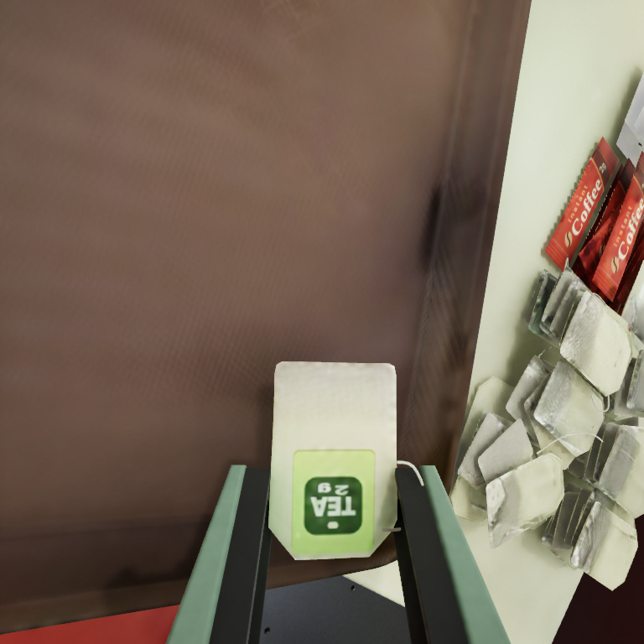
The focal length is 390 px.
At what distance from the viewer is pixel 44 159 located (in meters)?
0.128

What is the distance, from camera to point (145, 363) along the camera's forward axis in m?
0.146

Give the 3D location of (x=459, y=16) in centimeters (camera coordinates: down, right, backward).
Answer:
(-15.6, 7.0, -19.9)

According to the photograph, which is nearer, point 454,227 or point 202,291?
point 202,291

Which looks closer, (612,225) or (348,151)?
(348,151)

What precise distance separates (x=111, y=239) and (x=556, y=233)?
0.809ft

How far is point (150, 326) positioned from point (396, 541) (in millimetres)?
112

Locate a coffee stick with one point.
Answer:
(615, 244)

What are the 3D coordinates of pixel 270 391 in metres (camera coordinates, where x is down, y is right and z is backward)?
(0.030, -0.022, -0.169)

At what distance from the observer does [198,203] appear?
0.493ft

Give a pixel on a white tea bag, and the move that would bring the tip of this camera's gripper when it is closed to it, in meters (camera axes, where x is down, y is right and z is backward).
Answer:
(335, 507), offset (0.004, 0.001, 0.004)

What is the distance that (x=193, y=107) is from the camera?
14.7 cm

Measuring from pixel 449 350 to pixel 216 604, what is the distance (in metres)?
0.148

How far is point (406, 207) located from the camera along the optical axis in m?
0.193

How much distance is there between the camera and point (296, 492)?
0.119 metres

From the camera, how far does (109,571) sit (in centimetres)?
13.4

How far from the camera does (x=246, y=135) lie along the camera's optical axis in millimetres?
157

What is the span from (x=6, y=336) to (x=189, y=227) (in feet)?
0.231

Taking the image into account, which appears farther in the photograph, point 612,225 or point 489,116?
point 612,225
